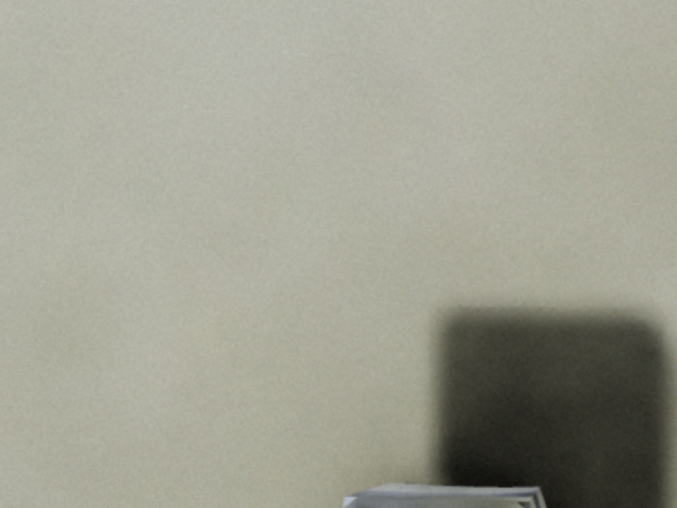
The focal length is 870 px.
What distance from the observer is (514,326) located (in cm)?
12.7

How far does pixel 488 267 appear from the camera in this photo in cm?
12.7

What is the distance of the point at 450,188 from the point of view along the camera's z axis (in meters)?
0.128

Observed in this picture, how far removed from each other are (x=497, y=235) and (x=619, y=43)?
0.033 meters

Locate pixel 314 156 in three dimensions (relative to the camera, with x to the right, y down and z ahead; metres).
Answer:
(-0.003, -0.014, 0.131)

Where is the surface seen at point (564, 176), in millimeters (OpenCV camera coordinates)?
(34, -11, 126)

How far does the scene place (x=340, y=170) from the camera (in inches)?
5.14

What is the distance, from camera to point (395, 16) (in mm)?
130

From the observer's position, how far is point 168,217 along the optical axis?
0.134 meters

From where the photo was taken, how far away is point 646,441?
12.4 centimetres

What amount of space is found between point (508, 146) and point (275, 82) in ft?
0.116

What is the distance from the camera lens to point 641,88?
0.411ft

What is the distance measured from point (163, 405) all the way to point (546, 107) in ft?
0.235

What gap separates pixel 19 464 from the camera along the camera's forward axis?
0.135m

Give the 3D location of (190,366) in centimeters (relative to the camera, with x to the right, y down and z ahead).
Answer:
(-2.1, 1.7, 13.2)

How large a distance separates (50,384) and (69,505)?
0.060 feet
